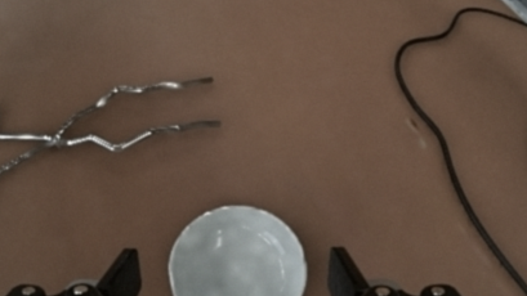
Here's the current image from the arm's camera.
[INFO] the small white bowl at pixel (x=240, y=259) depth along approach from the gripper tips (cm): 2.0
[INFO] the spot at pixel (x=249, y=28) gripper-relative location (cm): right by 1.0; up by 13.5; forward by 14.6
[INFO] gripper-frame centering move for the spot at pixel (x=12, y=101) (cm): left by 19.4; up by 7.6
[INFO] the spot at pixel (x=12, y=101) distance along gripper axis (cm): 9.9
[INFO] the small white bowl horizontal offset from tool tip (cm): right by 0.3
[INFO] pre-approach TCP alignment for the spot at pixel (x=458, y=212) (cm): right by 14.7; up by 0.3
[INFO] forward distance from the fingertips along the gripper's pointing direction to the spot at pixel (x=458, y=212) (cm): 3.6
